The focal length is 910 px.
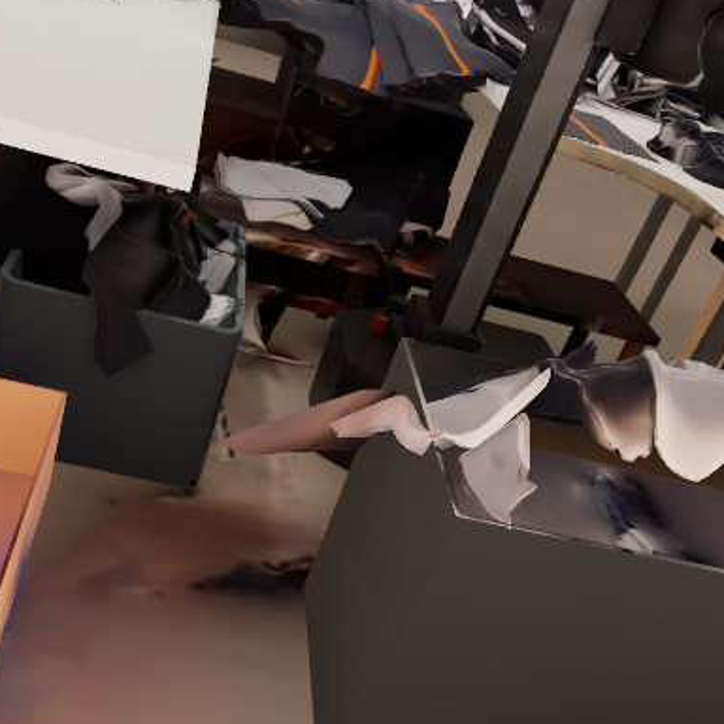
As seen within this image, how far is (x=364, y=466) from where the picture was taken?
5.077 feet

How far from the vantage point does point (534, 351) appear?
2.395 m

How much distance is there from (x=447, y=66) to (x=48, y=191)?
4.140ft

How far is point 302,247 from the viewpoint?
237.4cm

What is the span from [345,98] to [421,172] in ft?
0.973

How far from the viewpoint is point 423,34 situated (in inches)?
102.97

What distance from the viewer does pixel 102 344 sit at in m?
1.650

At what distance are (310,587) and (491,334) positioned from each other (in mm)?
951

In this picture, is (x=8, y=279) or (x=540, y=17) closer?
(x=8, y=279)

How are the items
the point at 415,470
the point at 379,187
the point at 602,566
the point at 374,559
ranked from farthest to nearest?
1. the point at 379,187
2. the point at 374,559
3. the point at 415,470
4. the point at 602,566

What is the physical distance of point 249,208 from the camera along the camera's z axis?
2313 mm

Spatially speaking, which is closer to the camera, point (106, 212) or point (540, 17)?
point (106, 212)

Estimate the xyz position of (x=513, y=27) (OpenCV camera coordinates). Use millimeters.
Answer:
(476, -1064, 2987)

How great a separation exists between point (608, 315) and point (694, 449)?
1.451 m

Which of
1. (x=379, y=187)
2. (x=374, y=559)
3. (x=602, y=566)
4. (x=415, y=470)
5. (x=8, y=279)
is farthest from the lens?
(x=379, y=187)

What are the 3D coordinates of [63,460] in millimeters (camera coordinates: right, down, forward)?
(-620, 205, 1840)

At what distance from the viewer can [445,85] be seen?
8.798ft

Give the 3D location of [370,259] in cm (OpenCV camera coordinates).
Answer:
(1.9, -27.4, 245.7)

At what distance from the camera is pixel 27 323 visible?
5.517ft

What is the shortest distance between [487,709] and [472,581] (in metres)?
0.245

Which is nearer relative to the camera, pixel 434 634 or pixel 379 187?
pixel 434 634

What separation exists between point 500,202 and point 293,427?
2.419ft

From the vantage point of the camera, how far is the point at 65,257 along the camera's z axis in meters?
1.812
